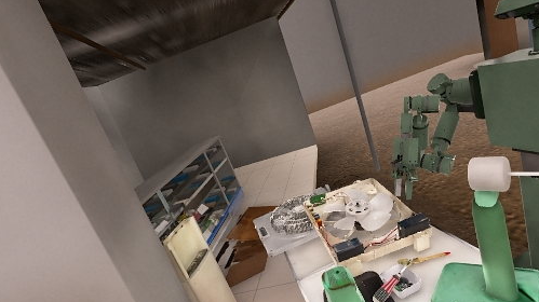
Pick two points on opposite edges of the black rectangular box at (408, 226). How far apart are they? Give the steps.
Actual span ≈ 11.9 cm
Endpoints: (397, 231), (428, 218)
Apparent span = √((428 - 397)² + (231 - 218)²) = 34 px
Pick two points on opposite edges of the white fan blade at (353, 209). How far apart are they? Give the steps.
Actual span ≈ 27.2 cm
Endpoints: (324, 208), (390, 211)
Apparent span = √((390 - 324)² + (211 - 208)²) = 66 px
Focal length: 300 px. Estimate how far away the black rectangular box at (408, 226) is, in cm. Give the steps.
Distance = focal length × actual span / apparent span = 300 × 11.9 / 34 = 105.0 cm
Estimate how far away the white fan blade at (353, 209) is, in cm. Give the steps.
Distance = focal length × actual span / apparent span = 300 × 27.2 / 66 = 123.6 cm
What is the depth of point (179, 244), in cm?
175.2
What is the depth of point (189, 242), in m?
1.84
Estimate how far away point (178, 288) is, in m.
1.42
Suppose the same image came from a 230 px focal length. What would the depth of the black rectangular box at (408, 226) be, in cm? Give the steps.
Distance = focal length × actual span / apparent span = 230 × 11.9 / 34 = 80.5 cm
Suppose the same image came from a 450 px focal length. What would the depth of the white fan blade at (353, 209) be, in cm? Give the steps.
Distance = focal length × actual span / apparent span = 450 × 27.2 / 66 = 185.5 cm
